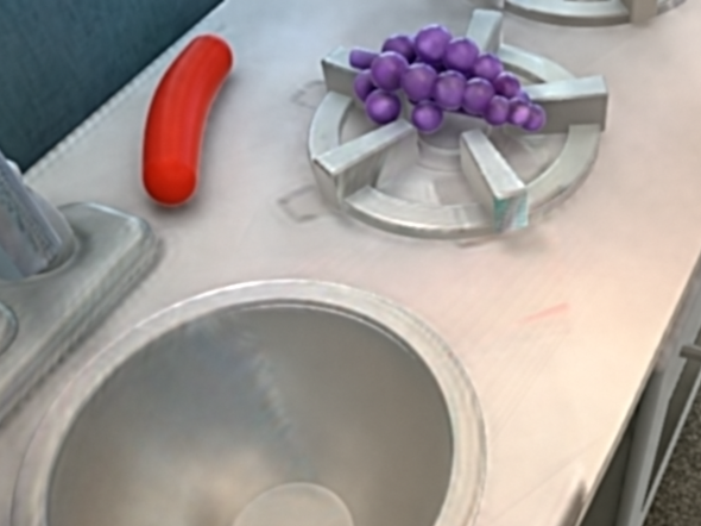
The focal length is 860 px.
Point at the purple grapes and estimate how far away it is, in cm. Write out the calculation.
Position in the image: (443, 62)
Endpoints: (355, 79), (516, 78)
Apparent size = √((516 − 355)² + (79 − 78)²) = 161 px
Real size ≈ 7.2 cm
Distance from the camera = focal length × real size ÷ apparent size = 860 × 7.2 ÷ 161 = 38.5 cm
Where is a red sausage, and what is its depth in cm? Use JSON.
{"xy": [164, 166], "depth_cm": 35.7}
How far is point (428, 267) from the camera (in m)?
0.346
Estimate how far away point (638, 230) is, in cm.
35.2
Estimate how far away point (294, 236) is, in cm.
36.1
